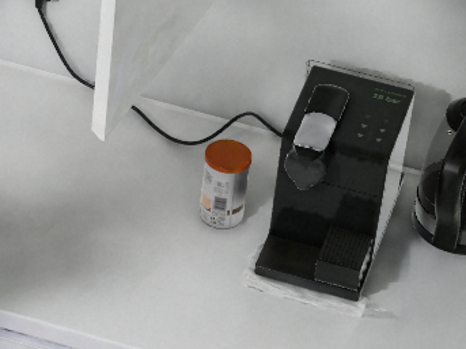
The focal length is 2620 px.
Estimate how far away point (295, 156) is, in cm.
406.7
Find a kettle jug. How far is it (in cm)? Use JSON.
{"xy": [447, 193], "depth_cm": 412.7}
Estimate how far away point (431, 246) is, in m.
4.280
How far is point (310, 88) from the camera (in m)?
4.191
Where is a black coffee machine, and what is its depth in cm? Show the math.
Location: (329, 251)
Endpoints: (308, 289), (363, 77)
Apparent size = sqrt((363 - 308)**2 + (289 - 77)**2) = 219 px
Actual size ~ 35.2 cm
Distance from the camera = focal length * actual size / apparent size = 2620 * 35.2 / 219 = 421.1 cm
